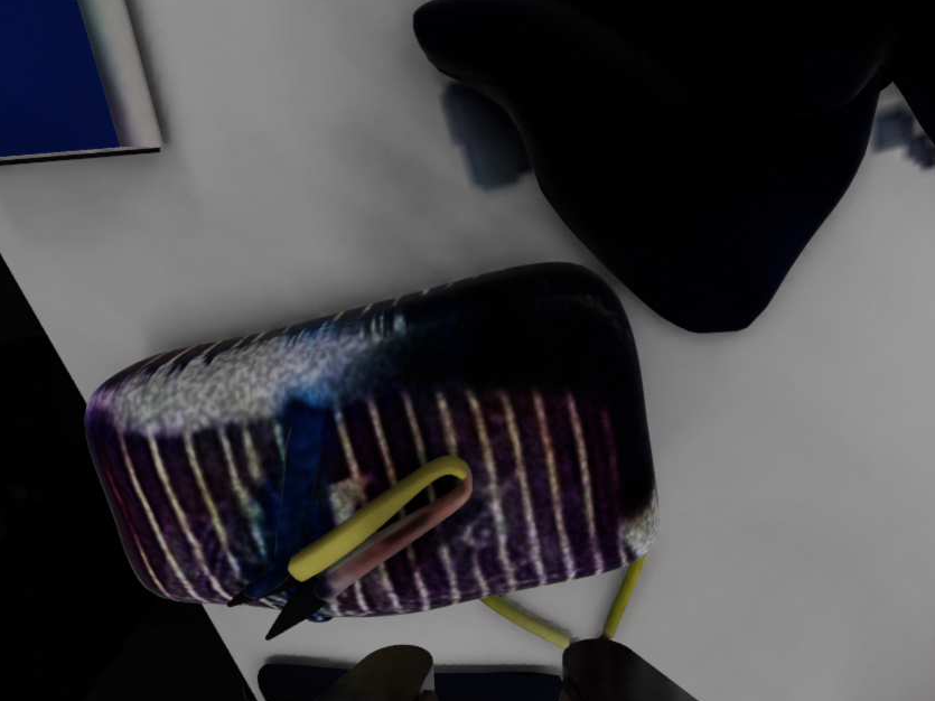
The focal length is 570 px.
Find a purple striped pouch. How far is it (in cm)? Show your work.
Pixel: (335, 411)
Opposite edges: (114, 518), (644, 400)
Apparent size = √((644 − 114)² + (518 − 400)²) = 543 px
True size ≈ 20.3 cm
Distance = focal length × true size ÷ apparent size = 570 × 20.3 ÷ 543 = 21.3 cm
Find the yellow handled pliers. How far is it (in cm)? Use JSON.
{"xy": [541, 632], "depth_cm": 31.9}
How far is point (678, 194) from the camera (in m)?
0.22
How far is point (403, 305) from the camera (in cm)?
21.8
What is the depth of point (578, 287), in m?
0.20
